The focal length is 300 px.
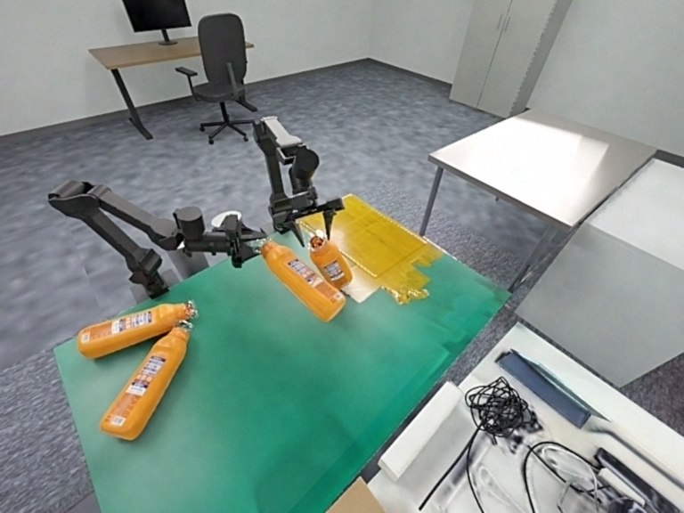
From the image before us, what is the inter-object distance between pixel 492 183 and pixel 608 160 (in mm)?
779

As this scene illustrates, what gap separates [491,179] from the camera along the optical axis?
1523mm

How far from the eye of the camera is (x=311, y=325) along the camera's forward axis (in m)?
0.944

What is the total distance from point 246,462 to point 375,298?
570 millimetres

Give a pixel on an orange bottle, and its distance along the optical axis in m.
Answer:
(138,409), 0.707 m

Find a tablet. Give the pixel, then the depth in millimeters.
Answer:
(561, 399), 797 millimeters

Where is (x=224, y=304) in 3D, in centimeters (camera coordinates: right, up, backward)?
(-38.2, -15.5, -99.1)

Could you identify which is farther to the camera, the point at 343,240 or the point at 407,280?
the point at 343,240

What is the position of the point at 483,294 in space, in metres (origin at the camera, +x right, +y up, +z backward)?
(0.485, -0.130, -1.045)

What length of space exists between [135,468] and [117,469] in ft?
0.133

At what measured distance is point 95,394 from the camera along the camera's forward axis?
787mm

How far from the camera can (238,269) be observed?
3.597 feet

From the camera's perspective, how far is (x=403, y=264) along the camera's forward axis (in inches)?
44.63

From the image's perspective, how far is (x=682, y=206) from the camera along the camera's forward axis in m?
1.463

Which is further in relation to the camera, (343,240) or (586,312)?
(586,312)

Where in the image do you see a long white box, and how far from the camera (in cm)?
(436,418), 72.3 cm

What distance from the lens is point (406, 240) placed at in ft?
3.994

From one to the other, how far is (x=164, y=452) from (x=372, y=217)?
1.028 m

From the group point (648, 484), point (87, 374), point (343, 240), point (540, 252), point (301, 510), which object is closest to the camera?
point (301, 510)

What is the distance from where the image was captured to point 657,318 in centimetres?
130.6
